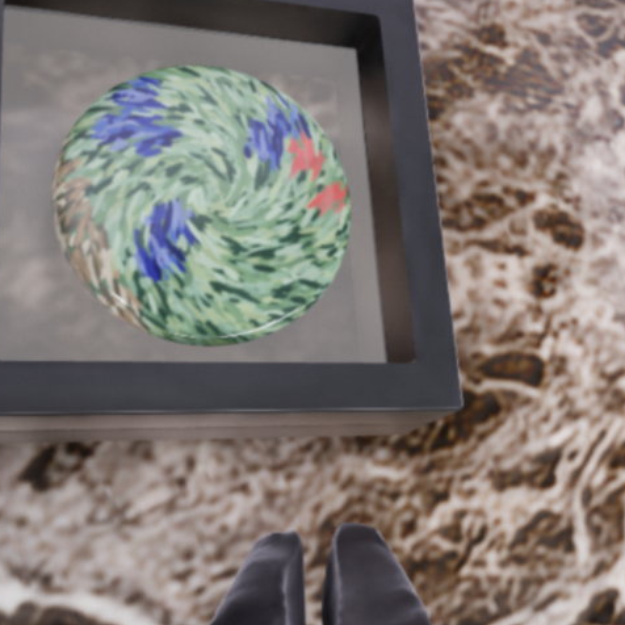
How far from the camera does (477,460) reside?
158 millimetres

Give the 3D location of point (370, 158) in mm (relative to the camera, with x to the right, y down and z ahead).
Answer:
(9, -24, 153)

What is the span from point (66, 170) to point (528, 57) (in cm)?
9.6

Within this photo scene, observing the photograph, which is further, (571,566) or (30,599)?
(571,566)

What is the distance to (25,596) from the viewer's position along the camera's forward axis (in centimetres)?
13.1

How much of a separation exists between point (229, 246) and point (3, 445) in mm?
41

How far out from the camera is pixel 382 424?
0.468 feet

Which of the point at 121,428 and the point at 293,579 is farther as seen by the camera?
the point at 121,428

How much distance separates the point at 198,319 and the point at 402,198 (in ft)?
0.114

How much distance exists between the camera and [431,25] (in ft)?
0.592

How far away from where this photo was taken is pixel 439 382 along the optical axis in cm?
13.6

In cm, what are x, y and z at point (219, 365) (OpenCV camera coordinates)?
(-1.2, 0.7, 12.6)

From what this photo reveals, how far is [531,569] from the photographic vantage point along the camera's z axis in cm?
15.5

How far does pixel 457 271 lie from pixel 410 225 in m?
0.028

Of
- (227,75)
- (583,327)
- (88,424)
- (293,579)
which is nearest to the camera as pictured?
(293,579)

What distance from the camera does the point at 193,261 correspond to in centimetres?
13.6

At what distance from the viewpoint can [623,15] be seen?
0.648 ft
